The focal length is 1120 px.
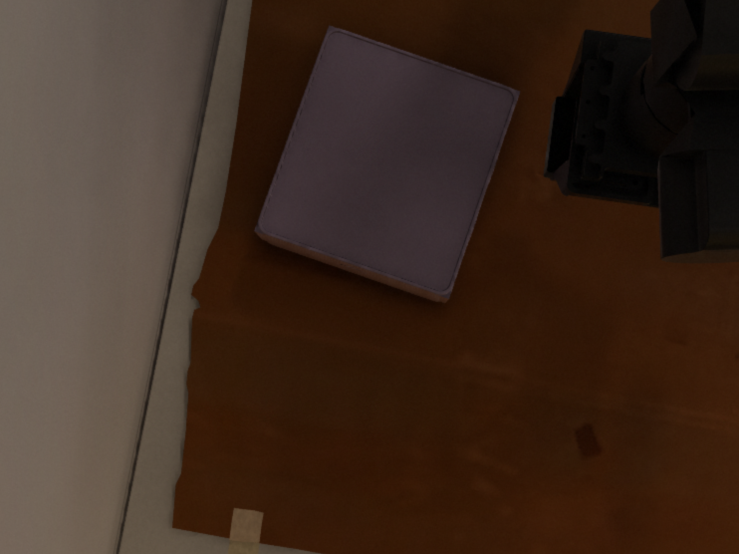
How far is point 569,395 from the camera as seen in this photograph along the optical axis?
0.804 m

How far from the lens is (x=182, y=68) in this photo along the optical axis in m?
0.744

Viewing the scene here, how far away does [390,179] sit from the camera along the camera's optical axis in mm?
766

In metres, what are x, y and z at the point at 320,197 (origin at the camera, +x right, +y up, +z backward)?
(-0.034, 0.054, -0.766)

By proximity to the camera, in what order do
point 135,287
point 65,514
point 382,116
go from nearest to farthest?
point 65,514, point 135,287, point 382,116

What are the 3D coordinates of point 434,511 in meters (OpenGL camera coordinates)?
(0.047, -0.167, -0.798)

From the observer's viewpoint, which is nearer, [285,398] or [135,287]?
[135,287]

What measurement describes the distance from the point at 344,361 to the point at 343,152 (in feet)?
0.495

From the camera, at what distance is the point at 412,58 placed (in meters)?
0.774

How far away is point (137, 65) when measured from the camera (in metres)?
0.631

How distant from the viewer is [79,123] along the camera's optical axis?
54.3cm

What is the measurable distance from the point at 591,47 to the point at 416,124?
0.153m

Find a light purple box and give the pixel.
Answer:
(340,190)

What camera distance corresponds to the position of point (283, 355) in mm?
809

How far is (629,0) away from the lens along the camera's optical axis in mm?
829

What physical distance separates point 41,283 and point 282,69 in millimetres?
347

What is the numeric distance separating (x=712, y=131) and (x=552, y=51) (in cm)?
34.0

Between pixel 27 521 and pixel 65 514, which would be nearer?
pixel 27 521
